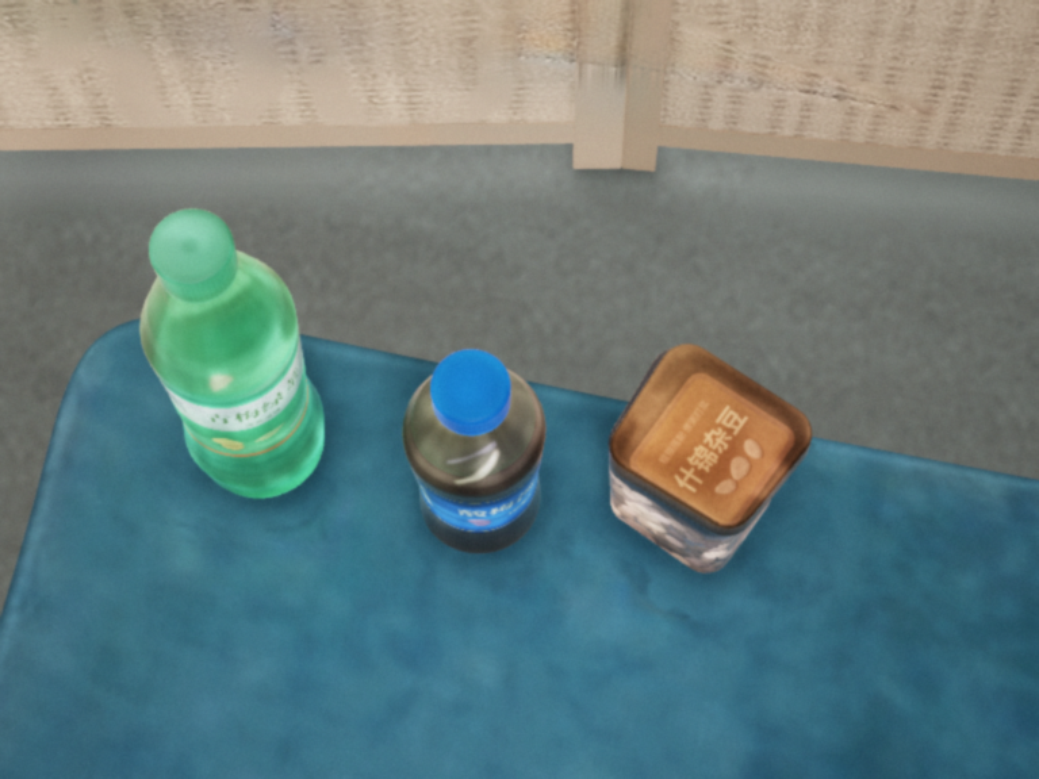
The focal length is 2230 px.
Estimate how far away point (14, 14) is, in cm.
167.3
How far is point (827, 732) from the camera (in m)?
0.968
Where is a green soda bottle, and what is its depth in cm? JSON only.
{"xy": [237, 349], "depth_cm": 85.7}
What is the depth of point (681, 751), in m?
0.966
